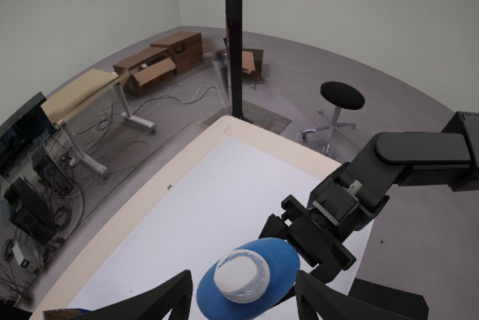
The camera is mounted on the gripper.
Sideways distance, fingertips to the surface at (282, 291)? 0.027 metres right
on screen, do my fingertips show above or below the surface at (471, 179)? below
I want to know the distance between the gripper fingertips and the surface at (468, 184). approximately 0.325 metres
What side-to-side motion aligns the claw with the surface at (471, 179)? 0.302 metres right
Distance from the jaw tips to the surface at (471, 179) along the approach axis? approximately 0.073 metres
